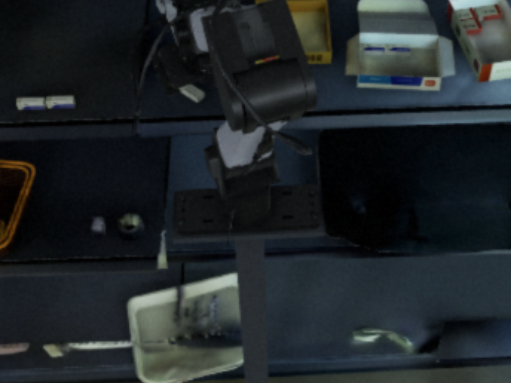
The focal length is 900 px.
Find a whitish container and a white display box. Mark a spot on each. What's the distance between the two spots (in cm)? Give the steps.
Whitish container: pixel (162, 319), depth ≈ 200.5 cm
White display box: pixel (424, 66), depth ≈ 148.6 cm
Gap across the image ≈ 76.4 cm
Depth gap = 200.5 - 148.6 = 51.9 cm
Total distance = √(gap across the image² + depth gap²) = √(76.4² + 51.9²) = 92.4 cm
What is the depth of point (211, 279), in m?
2.03
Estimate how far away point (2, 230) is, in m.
1.65
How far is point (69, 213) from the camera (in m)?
1.74
